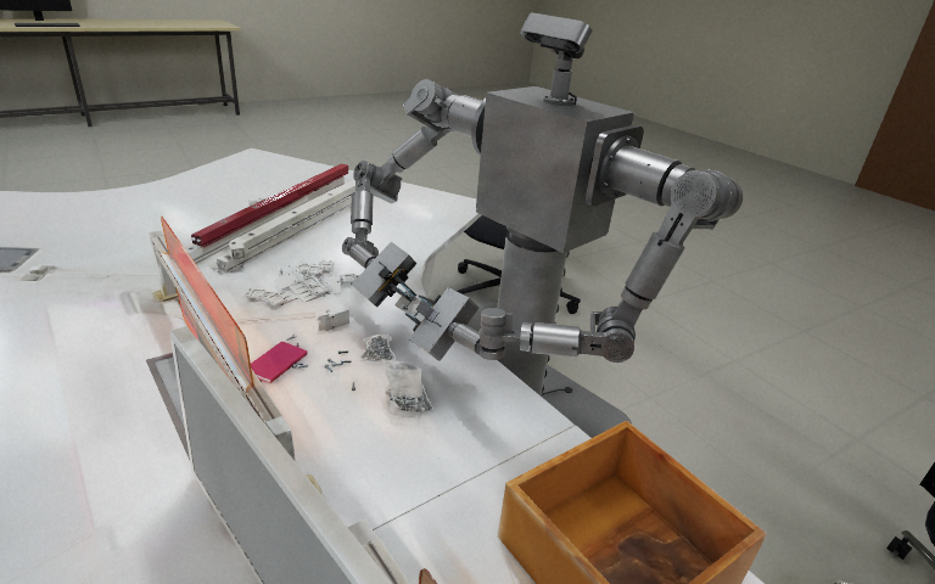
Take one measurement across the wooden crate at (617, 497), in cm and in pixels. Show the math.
Real size ~ 37.7 cm
Opposite edges: (503, 502), (727, 502)
Apparent size = 727 - 503 = 224 px
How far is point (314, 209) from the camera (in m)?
2.100
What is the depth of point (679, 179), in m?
1.088
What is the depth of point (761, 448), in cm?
237.0
